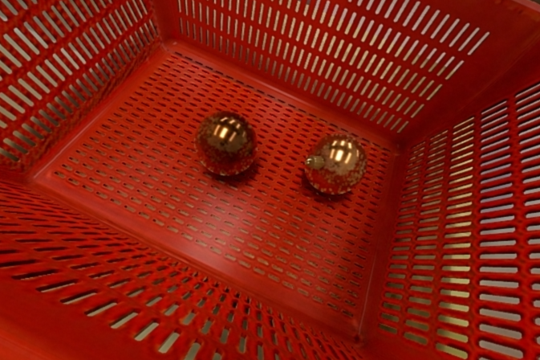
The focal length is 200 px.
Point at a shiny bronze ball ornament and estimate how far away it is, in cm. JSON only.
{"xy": [218, 146], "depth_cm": 13.5}
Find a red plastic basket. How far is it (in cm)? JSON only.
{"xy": [66, 352], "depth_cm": 4.2}
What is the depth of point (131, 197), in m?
0.158
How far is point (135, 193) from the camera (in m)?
0.159
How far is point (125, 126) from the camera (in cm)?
17.8
